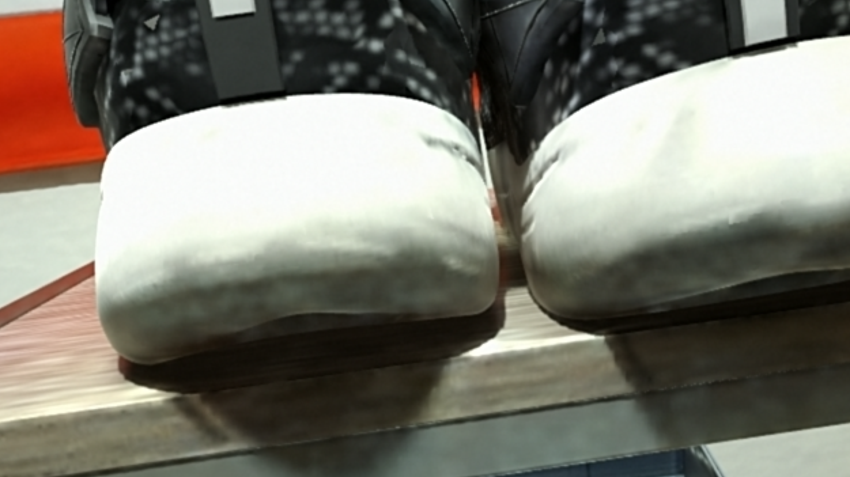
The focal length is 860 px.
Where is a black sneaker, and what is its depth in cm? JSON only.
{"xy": [271, 22], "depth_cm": 13.8}
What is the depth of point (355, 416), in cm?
15.3
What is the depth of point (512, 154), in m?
0.210
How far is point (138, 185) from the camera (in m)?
0.142
